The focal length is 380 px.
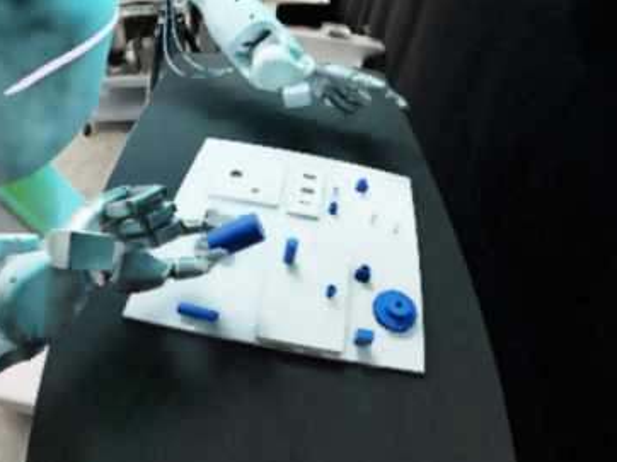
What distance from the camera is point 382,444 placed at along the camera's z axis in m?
0.372

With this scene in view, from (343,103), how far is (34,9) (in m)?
0.523

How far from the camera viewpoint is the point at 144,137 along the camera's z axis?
675 mm

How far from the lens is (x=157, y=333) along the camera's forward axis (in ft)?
1.371

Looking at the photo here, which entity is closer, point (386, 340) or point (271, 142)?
point (386, 340)

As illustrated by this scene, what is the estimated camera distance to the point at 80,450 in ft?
0.996

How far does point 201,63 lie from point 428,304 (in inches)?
32.54

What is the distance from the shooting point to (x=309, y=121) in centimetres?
78.6

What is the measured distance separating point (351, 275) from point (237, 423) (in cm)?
25.2

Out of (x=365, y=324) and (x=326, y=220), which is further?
(x=326, y=220)

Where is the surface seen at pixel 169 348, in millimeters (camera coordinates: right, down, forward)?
(-163, 135, 408)

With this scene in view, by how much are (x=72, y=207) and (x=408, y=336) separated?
629 mm

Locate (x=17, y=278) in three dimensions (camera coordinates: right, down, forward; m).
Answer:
(-0.216, 0.026, 0.223)

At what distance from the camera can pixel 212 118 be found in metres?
0.744

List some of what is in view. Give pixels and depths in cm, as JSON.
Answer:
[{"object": "blue large cylinder", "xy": [251, 231], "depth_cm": 39.3}]

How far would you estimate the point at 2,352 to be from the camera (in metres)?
0.227

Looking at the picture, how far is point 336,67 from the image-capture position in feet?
2.060

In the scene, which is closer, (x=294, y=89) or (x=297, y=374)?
(x=297, y=374)
